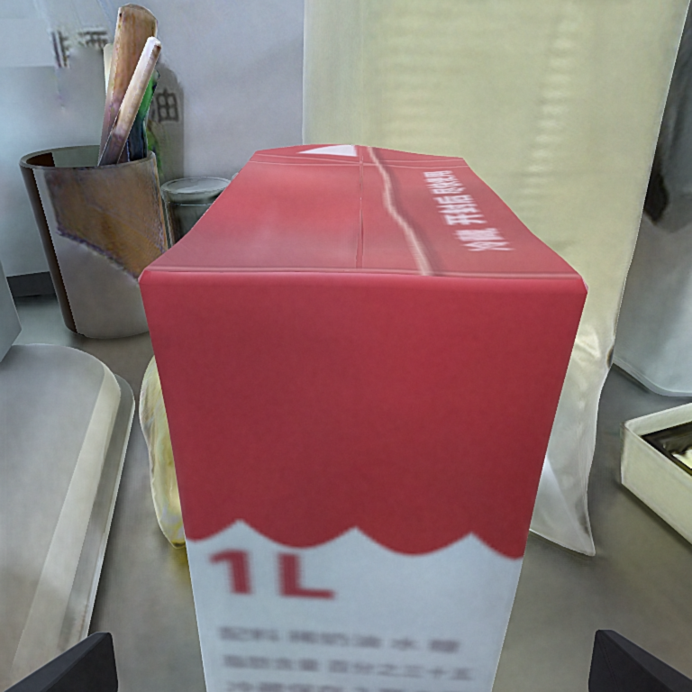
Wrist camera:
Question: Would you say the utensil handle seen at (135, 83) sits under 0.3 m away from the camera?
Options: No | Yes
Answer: No

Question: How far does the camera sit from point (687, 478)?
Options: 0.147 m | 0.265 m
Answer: 0.265 m

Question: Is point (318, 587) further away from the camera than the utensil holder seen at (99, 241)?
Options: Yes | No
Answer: No

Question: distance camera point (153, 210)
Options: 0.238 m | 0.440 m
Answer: 0.440 m

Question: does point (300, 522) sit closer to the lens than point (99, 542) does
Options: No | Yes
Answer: Yes

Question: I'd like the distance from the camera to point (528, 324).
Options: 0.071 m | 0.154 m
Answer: 0.071 m

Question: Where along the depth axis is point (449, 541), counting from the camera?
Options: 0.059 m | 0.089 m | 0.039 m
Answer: 0.089 m

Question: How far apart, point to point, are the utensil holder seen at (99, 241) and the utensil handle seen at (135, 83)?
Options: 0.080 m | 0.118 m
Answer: 0.118 m

